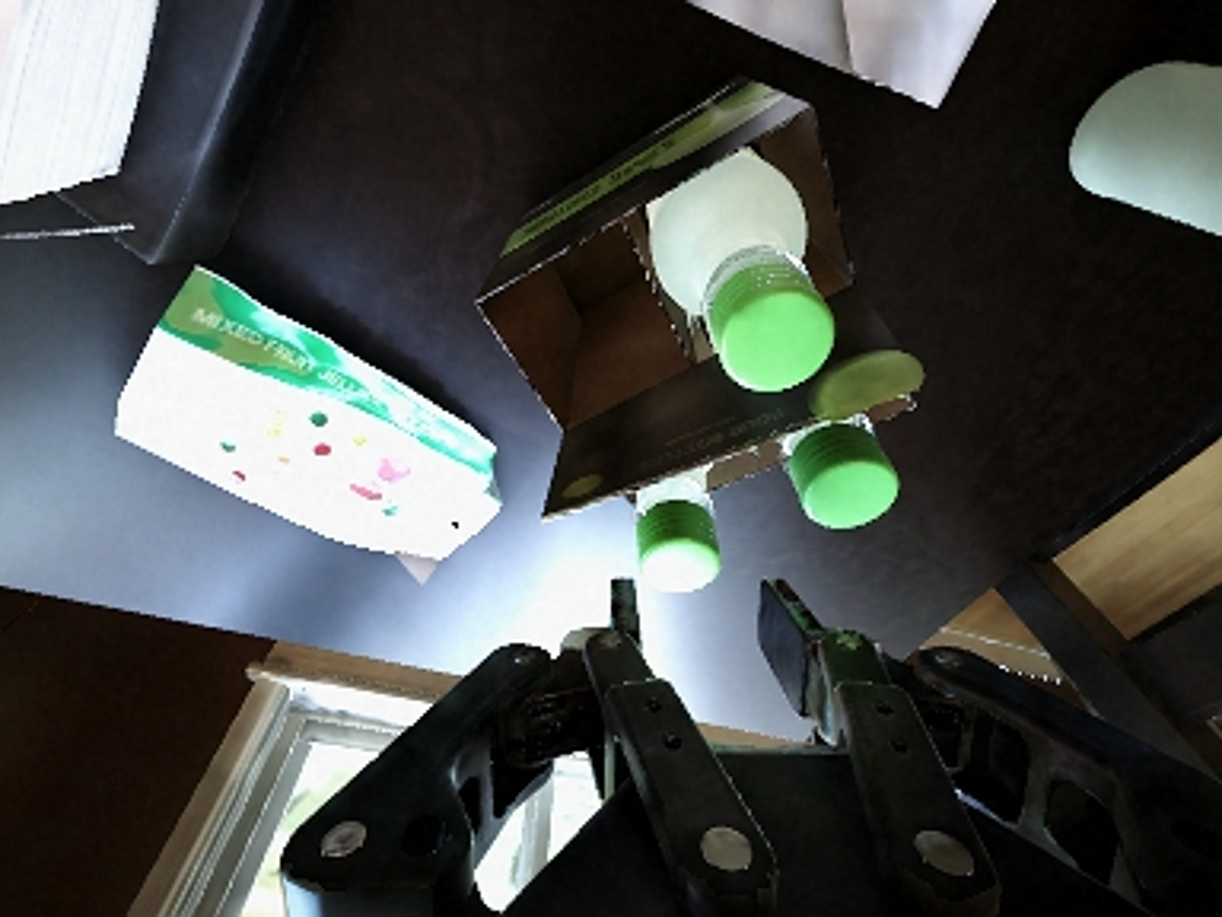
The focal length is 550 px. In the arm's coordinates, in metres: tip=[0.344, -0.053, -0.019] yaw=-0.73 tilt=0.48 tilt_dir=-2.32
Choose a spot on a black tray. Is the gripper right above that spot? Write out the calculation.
Black tray: pixel (227, 58)
Where the gripper would land: (693, 588)
Error right in the image ≈ -0.171 m
Error up in the image ≈ 0.128 m
Image right, in the arm's axes = (cos(yaw), sin(yaw)) = (cos(-0.73), sin(-0.73)) = (0.745, -0.667)
Image up, in the arm's axes = (-sin(yaw), cos(yaw)) = (0.667, 0.745)
Move = error right × image right + error up × image up = -0.171 × (0.745, -0.667) + 0.128 × (0.667, 0.745) = (-0.042, 0.209) m
Target = tip + move = (0.344, -0.053) + (-0.042, 0.209) = (0.302, 0.156) m
Distance to move = √((-0.042)² + 0.209²) = 0.213 m
Lined up (within 0.02 m)? 0.213 ≥ 0.02, so no
